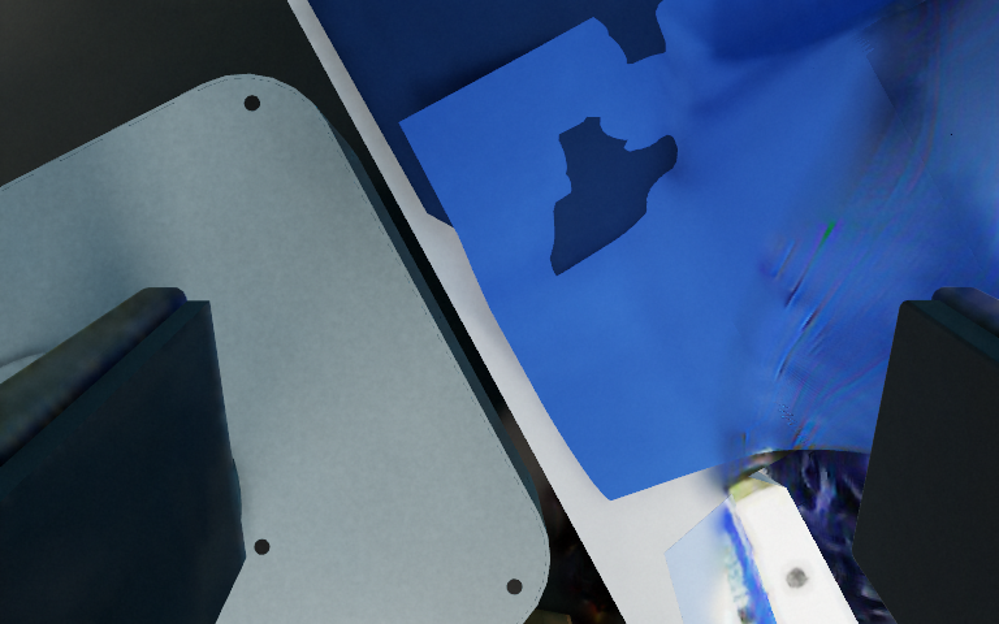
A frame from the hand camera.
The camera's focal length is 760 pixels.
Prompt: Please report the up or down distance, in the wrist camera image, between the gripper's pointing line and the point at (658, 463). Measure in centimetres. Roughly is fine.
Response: 8 down

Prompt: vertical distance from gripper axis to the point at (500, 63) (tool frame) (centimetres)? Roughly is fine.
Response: 3 up

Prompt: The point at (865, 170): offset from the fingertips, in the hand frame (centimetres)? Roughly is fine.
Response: 6 right, then 1 up, then 7 forward

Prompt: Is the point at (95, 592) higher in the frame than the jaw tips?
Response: no

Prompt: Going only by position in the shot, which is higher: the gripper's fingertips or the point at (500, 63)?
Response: the point at (500, 63)

